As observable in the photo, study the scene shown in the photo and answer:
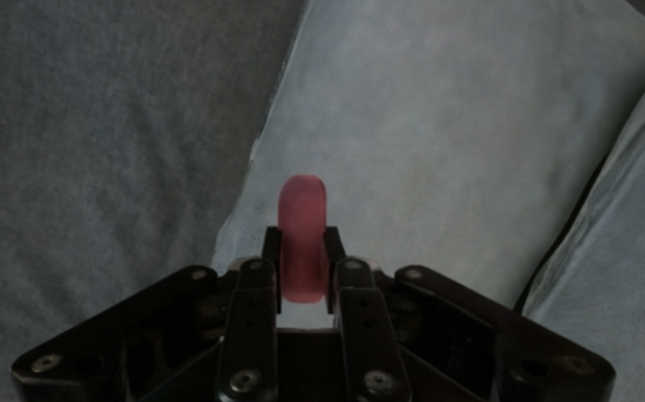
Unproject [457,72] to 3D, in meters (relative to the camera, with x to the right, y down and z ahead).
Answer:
(0.093, -0.089, 0.284)

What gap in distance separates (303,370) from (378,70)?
9.46 inches

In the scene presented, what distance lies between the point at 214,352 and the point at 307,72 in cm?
25.6

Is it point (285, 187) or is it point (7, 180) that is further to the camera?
point (7, 180)

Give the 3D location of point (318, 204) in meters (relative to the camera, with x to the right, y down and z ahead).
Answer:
(-0.002, 0.001, 0.166)

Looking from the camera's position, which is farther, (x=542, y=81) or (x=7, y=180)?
(x=7, y=180)

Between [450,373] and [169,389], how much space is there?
7.9 centimetres

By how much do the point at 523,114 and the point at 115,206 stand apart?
46.4 cm

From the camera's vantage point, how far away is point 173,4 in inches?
15.69

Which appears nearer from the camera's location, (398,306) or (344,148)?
(398,306)

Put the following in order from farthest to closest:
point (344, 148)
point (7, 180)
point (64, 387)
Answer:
point (7, 180) → point (344, 148) → point (64, 387)

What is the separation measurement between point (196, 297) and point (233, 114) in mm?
365

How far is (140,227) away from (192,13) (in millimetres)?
273

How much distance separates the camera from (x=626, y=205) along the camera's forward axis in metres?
0.294

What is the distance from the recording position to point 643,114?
31.7cm

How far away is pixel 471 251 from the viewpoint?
32.5 cm

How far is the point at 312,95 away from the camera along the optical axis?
0.305m

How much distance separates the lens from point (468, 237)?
320mm

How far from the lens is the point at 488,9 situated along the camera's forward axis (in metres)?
0.281

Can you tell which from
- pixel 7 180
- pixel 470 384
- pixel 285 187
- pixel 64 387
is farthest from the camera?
pixel 7 180

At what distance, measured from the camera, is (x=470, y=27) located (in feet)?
0.917

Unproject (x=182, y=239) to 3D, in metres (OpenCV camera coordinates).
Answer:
(-0.189, 0.052, 0.519)

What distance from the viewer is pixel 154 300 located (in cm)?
10.9
